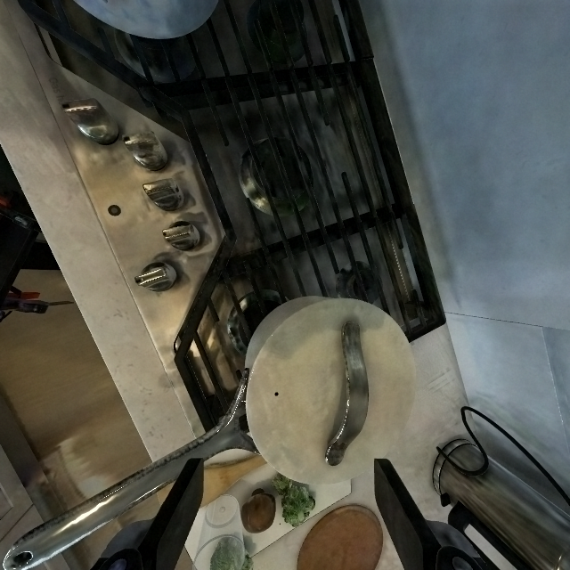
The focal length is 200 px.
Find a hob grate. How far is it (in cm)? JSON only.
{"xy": [398, 180], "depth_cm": 37.3}
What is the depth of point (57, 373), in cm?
105.2
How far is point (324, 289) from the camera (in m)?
0.34
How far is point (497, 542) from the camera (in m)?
0.35
